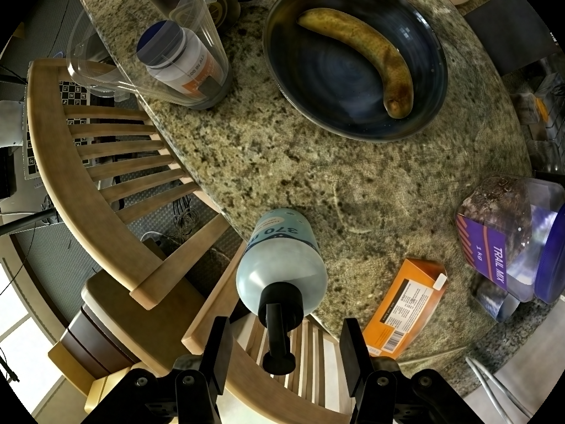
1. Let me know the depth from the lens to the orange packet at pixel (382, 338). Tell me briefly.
Depth: 274 mm.
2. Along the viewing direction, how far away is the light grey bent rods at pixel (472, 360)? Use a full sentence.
The camera is 285 mm from the light grey bent rods at pixel (472, 360).
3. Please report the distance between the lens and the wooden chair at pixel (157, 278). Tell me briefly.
About 233 mm.
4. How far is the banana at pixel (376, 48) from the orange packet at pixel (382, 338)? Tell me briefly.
Looks like 373 mm.
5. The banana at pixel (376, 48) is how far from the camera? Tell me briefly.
Maybe 169 mm.
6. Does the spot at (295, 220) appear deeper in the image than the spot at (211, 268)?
nope
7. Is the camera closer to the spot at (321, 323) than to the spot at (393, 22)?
nope
